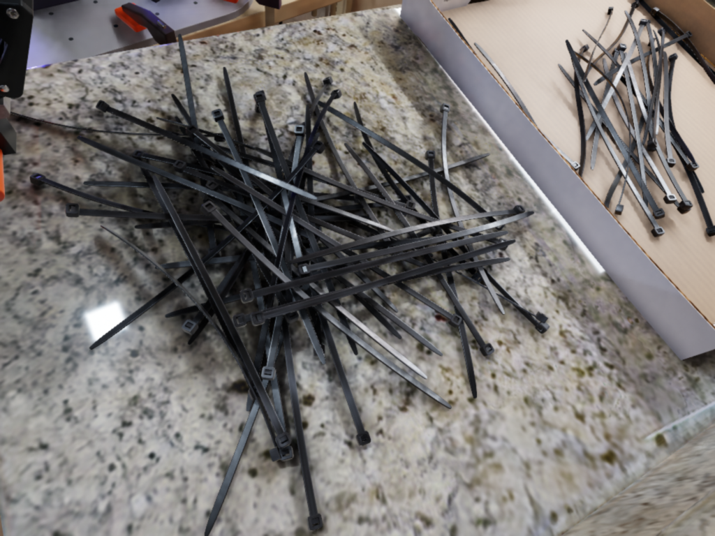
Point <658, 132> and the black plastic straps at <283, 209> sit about 383mm from each other.
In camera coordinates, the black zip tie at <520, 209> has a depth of 356mm.
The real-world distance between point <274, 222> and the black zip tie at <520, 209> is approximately 197mm.
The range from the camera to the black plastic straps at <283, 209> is 301mm.
